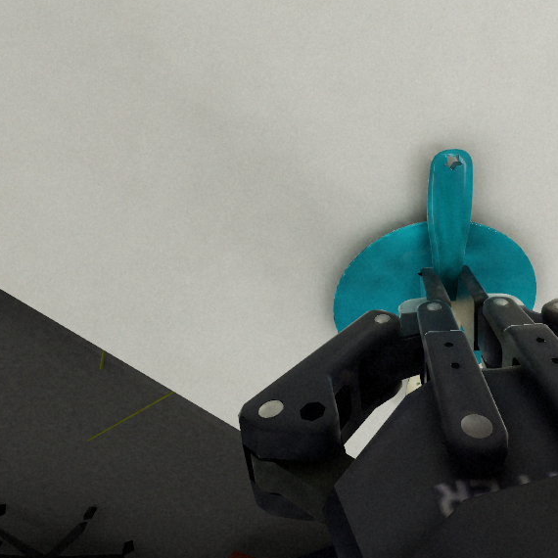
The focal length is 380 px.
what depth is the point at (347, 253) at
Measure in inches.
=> About 7 inches.
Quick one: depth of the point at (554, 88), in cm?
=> About 11 centimeters.
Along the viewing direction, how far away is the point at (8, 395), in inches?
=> About 67 inches.
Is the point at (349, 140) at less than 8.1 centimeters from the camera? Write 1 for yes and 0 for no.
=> 0
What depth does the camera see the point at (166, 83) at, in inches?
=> About 6 inches.
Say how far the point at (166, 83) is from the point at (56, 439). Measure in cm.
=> About 195 centimeters.
